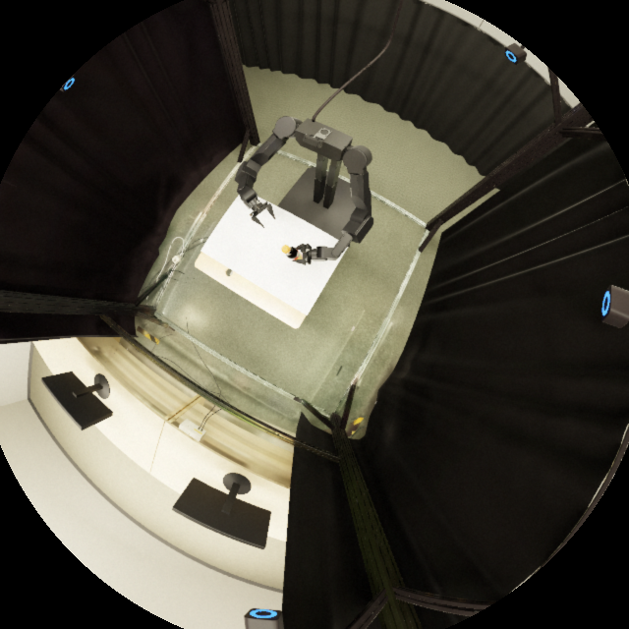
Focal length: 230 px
Prompt: How far is the surface at 291,286 from me, looking through this camera?
Response: 1.36 m

Prompt: What distance is the surface at 423,177 from the camera at?
Response: 2.10 m

Prompt: Which of the two, the surface at 267,344 or the surface at 292,317, is further from the camera?
Response: the surface at 267,344

